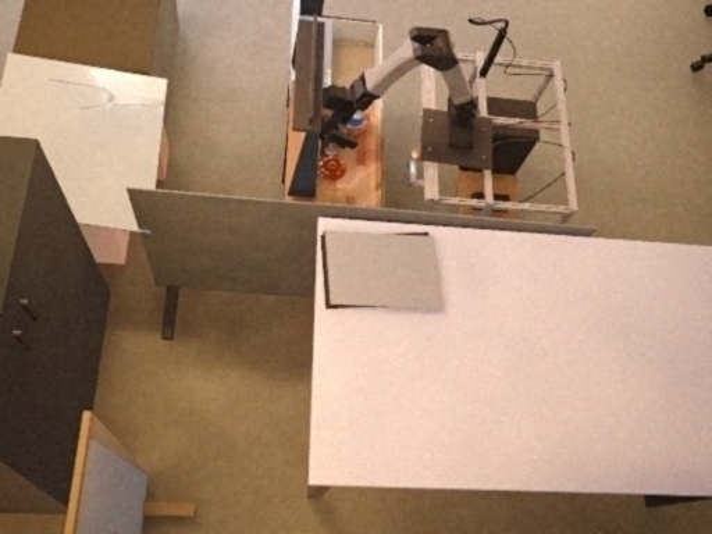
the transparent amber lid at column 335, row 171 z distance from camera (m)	2.22
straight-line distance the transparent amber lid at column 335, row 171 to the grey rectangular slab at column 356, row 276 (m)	0.44
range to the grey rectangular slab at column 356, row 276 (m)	1.92
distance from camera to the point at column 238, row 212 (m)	2.03
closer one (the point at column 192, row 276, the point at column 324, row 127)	point at column 324, row 127
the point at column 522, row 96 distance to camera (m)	3.13
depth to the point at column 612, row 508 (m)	2.51
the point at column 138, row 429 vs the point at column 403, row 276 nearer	point at column 403, row 276
